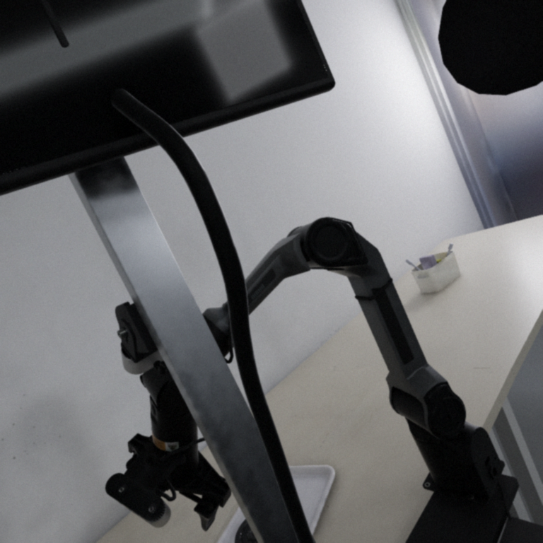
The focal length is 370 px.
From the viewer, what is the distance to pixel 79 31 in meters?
0.207

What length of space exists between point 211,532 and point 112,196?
0.754 meters

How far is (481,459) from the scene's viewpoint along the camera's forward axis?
49.0cm

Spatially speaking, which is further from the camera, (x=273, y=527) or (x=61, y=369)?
(x=61, y=369)

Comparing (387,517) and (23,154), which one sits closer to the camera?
(23,154)

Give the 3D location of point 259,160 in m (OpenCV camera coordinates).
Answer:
(-0.048, -0.436, 1.429)

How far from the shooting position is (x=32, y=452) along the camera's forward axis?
840 millimetres

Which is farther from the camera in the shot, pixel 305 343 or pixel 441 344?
pixel 305 343

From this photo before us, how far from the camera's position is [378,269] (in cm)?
49.1

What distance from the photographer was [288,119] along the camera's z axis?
157.7 centimetres

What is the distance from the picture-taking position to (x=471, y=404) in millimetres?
755

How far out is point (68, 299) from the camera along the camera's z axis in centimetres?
94.3

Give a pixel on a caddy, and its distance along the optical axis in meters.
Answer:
(448,266), 1.468 meters

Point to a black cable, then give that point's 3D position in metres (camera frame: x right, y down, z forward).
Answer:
[238,310], at (-0.018, 0.021, 0.195)

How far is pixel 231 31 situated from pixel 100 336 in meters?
0.907

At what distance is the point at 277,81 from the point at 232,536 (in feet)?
2.555

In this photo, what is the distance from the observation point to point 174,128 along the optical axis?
0.735ft

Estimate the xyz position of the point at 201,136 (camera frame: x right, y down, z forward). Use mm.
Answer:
(-248, -476, 1286)

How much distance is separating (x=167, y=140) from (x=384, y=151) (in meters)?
2.018
